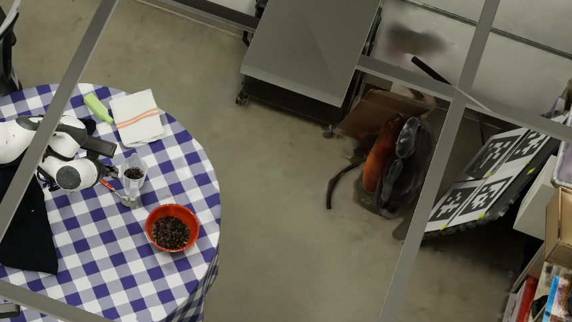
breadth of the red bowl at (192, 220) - 0.17 metres
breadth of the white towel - 0.14 metres
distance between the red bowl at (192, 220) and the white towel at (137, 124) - 0.38 metres
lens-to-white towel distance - 4.56 metres
